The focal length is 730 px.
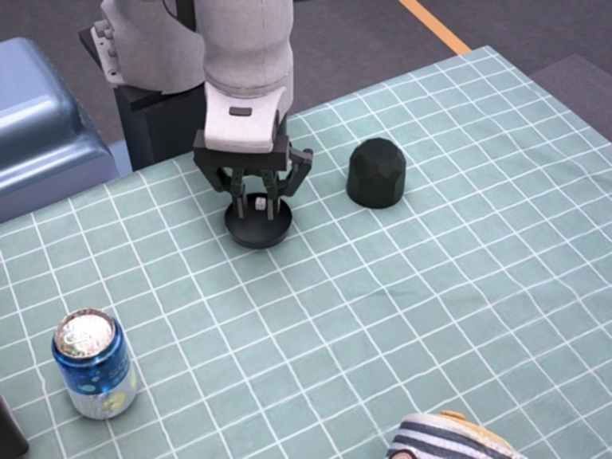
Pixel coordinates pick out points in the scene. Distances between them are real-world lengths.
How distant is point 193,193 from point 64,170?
0.243m

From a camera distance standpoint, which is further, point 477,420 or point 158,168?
point 158,168

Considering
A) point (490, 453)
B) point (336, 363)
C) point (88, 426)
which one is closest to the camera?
point (490, 453)

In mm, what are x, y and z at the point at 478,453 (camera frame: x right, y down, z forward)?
(142, 184, 600)

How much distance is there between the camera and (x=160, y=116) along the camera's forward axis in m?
1.063

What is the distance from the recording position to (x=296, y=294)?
833 mm

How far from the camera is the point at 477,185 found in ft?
3.125

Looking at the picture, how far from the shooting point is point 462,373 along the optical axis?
0.769 metres

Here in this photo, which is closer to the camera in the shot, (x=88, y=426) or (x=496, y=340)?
(x=88, y=426)

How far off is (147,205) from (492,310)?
1.430 feet

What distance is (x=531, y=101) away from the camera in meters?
1.065

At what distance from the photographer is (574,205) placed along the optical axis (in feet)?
3.048

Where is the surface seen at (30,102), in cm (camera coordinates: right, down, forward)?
(-38.4, -17.7, 101.8)

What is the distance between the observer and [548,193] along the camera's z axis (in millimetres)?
944

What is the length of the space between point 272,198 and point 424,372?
258 millimetres

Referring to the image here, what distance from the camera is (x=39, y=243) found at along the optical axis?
0.873m

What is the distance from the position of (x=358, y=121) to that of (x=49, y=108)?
432 mm
